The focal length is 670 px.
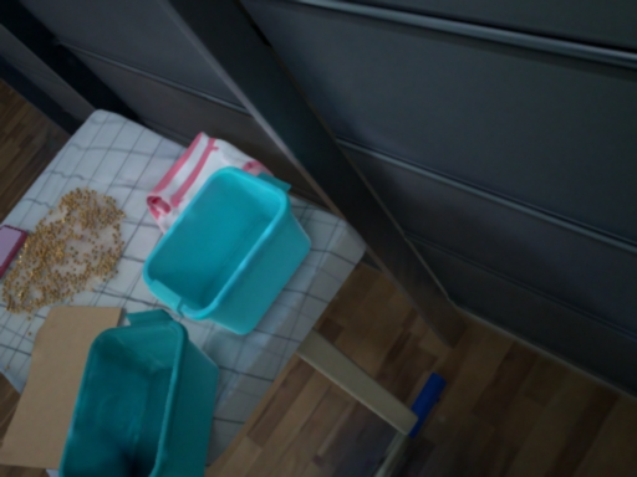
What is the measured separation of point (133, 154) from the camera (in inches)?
45.73

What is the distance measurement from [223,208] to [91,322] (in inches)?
11.06

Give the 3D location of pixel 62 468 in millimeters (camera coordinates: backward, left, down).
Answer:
(-754, 287, 259)

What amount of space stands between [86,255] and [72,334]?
0.131 metres

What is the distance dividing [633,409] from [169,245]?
0.985 metres

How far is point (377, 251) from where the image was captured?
1.182m

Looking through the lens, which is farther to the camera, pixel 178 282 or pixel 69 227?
pixel 69 227

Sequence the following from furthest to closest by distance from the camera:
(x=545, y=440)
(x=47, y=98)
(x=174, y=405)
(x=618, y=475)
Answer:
1. (x=47, y=98)
2. (x=545, y=440)
3. (x=618, y=475)
4. (x=174, y=405)

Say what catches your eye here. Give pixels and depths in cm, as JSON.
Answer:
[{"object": "teal plastic bin", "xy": [238, 220], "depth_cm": 92.9}]

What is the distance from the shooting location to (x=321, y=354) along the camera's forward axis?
109.8 cm

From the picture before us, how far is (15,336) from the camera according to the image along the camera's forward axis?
1066 mm

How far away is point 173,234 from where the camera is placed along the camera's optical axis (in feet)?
2.843

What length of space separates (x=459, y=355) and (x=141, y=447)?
876 millimetres

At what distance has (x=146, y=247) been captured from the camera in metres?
1.030

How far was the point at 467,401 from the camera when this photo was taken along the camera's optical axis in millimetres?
1473

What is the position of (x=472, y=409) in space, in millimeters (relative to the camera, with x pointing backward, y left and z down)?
(-1460, -334, 372)

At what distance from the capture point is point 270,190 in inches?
32.35

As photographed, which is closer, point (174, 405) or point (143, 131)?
point (174, 405)
